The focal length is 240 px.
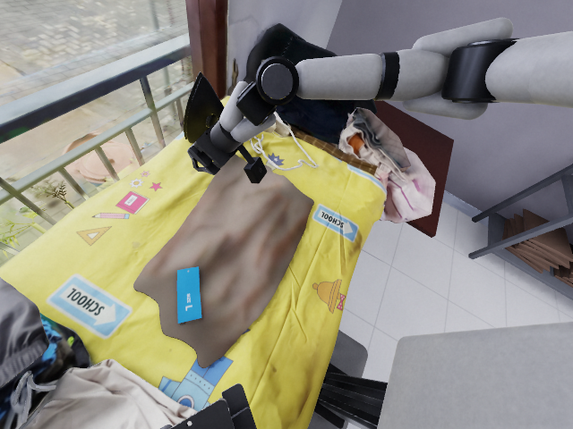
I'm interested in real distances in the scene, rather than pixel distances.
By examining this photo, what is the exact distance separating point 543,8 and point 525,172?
878 mm

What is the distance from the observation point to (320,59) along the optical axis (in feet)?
1.14

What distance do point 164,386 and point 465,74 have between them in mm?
668

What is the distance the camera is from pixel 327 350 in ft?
1.67

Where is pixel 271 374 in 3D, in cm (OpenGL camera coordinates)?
(-2.9, -31.1, -46.3)

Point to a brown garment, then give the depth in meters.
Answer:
[253,253], 0.567 meters

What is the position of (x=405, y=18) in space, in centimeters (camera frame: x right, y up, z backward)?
(63.2, 104.8, -127.3)

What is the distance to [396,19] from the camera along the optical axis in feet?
4.24

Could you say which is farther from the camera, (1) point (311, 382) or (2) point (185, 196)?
(2) point (185, 196)

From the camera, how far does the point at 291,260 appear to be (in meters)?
0.59

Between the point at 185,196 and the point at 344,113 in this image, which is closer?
the point at 185,196

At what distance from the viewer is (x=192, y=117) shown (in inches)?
23.52

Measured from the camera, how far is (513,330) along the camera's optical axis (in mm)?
252

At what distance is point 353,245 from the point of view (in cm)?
65.5

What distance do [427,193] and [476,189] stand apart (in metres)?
1.24

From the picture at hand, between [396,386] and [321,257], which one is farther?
[321,257]

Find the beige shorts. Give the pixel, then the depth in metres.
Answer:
[160, 412], 0.381 metres

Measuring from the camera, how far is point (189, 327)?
469 mm

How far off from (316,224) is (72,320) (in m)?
0.55
